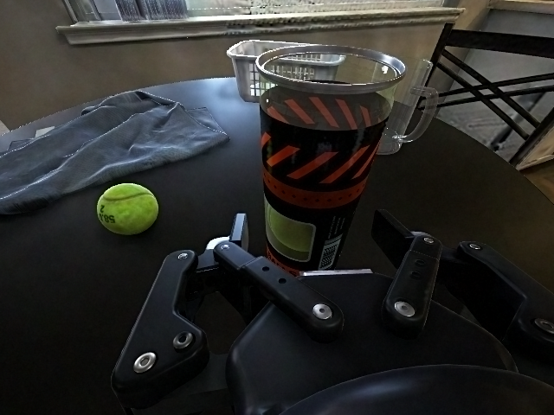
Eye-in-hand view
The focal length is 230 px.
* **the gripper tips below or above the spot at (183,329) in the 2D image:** above
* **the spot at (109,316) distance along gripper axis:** 1.0 in
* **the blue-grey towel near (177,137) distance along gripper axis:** 13.6 in
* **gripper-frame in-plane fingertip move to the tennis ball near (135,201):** 7.4 in to the left, then 1.3 in down
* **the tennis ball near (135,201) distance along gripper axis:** 4.3 in
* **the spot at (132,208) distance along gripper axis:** 4.1 in
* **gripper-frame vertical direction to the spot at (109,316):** down
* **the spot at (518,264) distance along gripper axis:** 2.5 in
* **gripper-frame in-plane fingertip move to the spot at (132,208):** 7.5 in to the left, then 1.5 in down
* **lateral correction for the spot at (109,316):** left
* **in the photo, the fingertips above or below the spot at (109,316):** above
